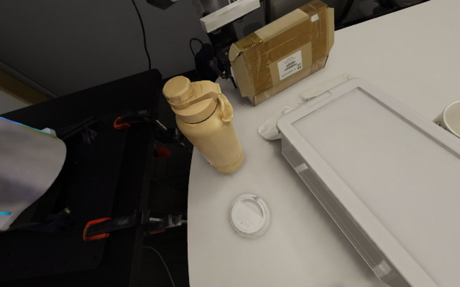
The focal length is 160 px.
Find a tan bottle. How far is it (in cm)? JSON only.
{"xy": [215, 135], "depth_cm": 25.6}
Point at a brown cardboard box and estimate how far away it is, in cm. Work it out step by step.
Position in the image: (277, 50)
Opposite edges: (235, 79), (334, 26)
Size in pixels = √((334 - 235)² + (79 - 26)²) = 112 px
True size ≈ 30.9 cm
Depth = focal length × true size / size in pixels = 160 × 30.9 / 112 = 44.1 cm
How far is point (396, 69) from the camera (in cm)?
44.7
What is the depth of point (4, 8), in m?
1.108
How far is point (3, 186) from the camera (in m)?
0.226
